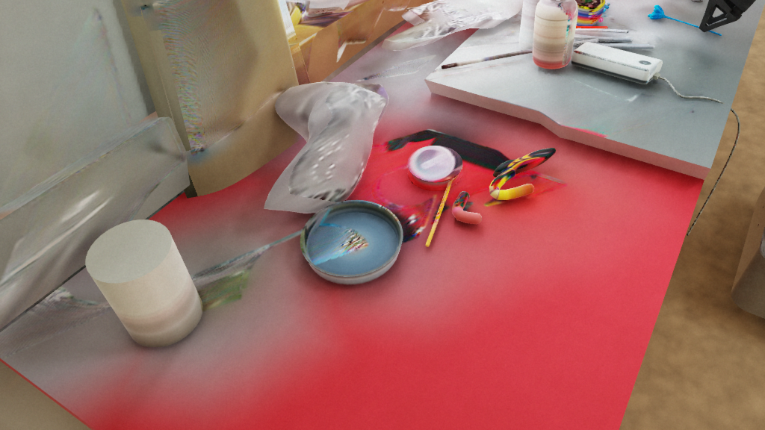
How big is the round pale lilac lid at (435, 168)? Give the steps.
True span ≈ 8.7 cm
Opposite edges: (407, 168), (462, 168)
Apparent span = 462 − 407 = 55 px
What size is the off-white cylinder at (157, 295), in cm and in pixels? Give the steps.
True span ≈ 16.5 cm
Opposite edges: (112, 227), (185, 336)
Apparent span = √((185 − 112)² + (336 − 227)²) = 131 px
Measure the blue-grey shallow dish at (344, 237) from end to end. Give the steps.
True span ≈ 14.5 cm
Opposite edges: (300, 242), (401, 242)
Apparent span = 401 − 300 = 101 px
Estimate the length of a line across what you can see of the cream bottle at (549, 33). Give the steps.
True span ≈ 7.0 cm
Opposite edges: (534, 32), (574, 35)
Apparent span = √((574 − 534)² + (35 − 32)²) = 40 px
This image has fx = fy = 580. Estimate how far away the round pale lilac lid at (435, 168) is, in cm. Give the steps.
Distance = focal length × true span ÷ apparent span = 580 × 8.7 ÷ 55 = 91.7 cm
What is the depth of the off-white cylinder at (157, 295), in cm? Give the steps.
Distance = focal length × true span ÷ apparent span = 580 × 16.5 ÷ 131 = 73.1 cm
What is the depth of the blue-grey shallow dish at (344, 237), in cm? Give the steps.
Distance = focal length × true span ÷ apparent span = 580 × 14.5 ÷ 101 = 83.3 cm
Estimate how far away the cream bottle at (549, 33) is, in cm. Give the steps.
Distance = focal length × true span ÷ apparent span = 580 × 7.0 ÷ 40 = 101.5 cm
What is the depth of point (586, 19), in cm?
119.8
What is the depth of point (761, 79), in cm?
233.6
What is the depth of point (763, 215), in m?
1.561
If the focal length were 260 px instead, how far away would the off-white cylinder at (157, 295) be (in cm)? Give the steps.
Distance = focal length × true span ÷ apparent span = 260 × 16.5 ÷ 131 = 32.7 cm
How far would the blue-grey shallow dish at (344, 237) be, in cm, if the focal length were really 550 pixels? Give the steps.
Distance = focal length × true span ÷ apparent span = 550 × 14.5 ÷ 101 = 79.0 cm
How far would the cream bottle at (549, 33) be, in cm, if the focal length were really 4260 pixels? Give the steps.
Distance = focal length × true span ÷ apparent span = 4260 × 7.0 ÷ 40 = 745.5 cm
